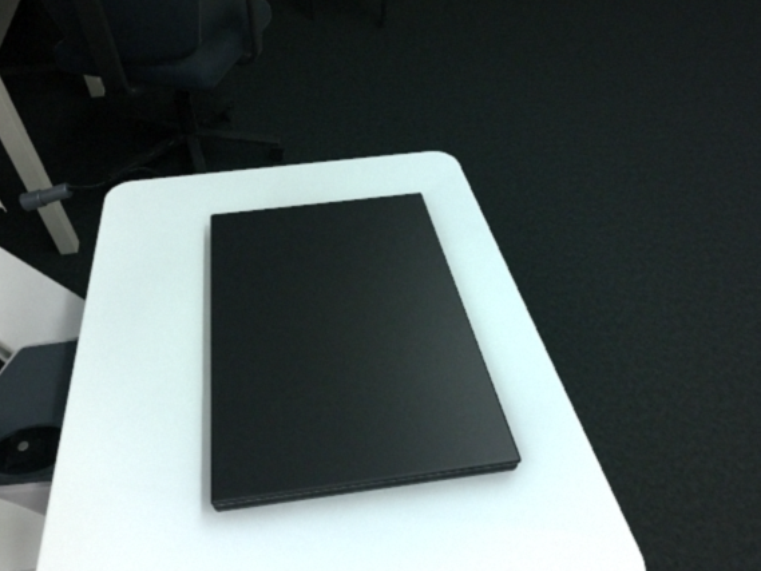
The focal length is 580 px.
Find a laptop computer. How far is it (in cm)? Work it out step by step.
Location: (313, 407)
Opposite edges: (210, 364), (471, 327)
Apparent size = √((471 − 210)² + (364 − 327)²) = 264 px
Real size ≈ 22.9 cm
Depth = focal length × real size / apparent size = 580 × 22.9 / 264 = 50.3 cm
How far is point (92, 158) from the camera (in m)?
2.107
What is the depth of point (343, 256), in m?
0.572
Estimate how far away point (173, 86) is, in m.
1.582
